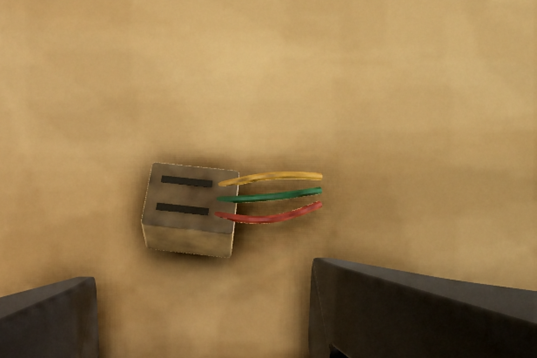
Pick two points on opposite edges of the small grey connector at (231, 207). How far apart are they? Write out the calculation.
True size ≈ 1.4 cm
Opposite edges: (228, 257), (234, 170)
Size in pixels = √((234 − 228)² + (257 − 170)²) = 87 px
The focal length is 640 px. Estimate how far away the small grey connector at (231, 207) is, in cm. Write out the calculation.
Distance from the camera = focal length × true size ÷ size in pixels = 640 × 1.4 ÷ 87 = 10.3 cm
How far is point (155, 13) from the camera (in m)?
0.132
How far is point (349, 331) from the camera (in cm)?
7.0
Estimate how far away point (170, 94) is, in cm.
12.1
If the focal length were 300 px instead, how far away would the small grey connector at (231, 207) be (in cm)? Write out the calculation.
Distance from the camera = focal length × true size ÷ size in pixels = 300 × 1.4 ÷ 87 = 4.8 cm
